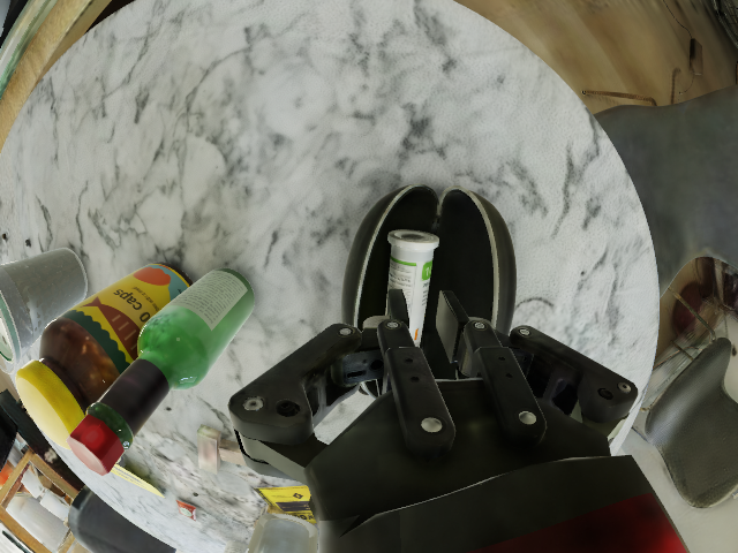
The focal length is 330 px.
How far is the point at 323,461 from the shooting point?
6.6 centimetres

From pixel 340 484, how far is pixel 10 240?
1.625 feet

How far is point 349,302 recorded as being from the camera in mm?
188

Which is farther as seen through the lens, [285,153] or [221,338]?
[285,153]

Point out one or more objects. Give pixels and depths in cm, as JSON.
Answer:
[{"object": "chair", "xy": [686, 431], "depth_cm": 73.7}, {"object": "green bottle", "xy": [178, 350], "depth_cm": 14.9}, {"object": "yellow flat package", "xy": [121, 475], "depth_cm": 36.2}]

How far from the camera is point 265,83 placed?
0.642 feet

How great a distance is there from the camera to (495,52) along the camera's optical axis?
0.605ft

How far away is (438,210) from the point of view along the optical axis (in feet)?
0.719

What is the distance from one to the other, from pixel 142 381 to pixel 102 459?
0.151 ft

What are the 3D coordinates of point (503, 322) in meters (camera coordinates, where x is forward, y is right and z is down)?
(0.174, 0.076, 0.026)

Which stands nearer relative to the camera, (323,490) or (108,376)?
(323,490)

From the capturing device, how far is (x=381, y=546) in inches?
1.37

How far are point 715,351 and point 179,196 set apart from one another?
1402 mm

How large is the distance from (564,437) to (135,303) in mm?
235

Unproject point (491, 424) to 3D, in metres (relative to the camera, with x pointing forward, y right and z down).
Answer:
(0.077, 0.033, 0.040)

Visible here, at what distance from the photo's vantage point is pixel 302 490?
0.337 metres

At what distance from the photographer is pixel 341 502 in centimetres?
5.6
